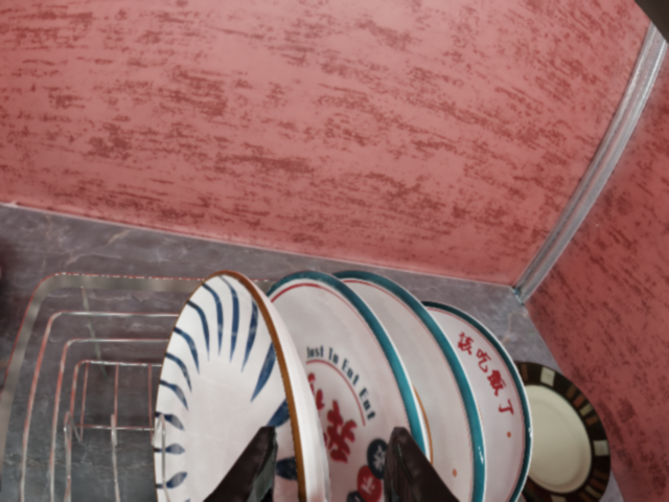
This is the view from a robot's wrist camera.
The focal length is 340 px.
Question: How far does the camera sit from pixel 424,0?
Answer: Around 30.9 cm.

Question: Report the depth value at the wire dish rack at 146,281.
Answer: Around 22.4 cm.

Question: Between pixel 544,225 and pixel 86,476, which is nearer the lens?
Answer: Pixel 86,476.

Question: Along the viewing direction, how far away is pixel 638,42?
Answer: Around 34.1 cm.

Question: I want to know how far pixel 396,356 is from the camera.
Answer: Around 11.0 cm.

